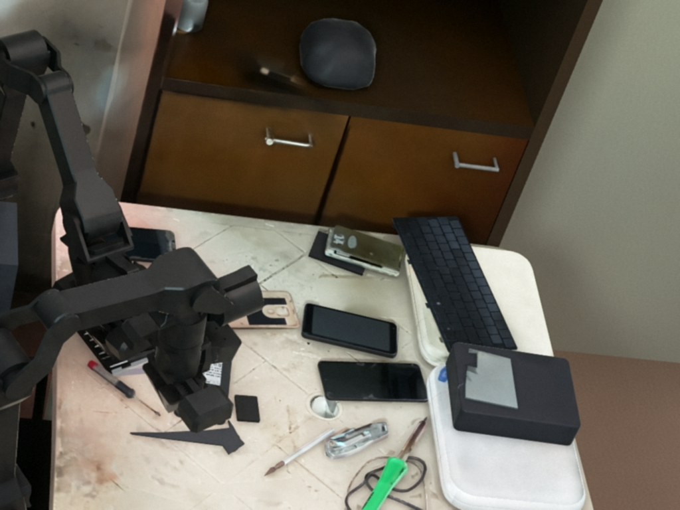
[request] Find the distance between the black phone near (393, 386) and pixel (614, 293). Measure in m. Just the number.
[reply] 1.23
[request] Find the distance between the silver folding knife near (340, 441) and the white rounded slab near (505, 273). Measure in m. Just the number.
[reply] 0.48
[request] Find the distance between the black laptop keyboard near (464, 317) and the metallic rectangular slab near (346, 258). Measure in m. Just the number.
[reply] 0.22
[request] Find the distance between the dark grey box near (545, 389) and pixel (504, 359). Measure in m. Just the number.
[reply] 0.08
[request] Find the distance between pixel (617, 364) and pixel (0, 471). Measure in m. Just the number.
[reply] 2.05
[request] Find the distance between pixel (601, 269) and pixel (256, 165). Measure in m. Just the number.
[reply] 1.08
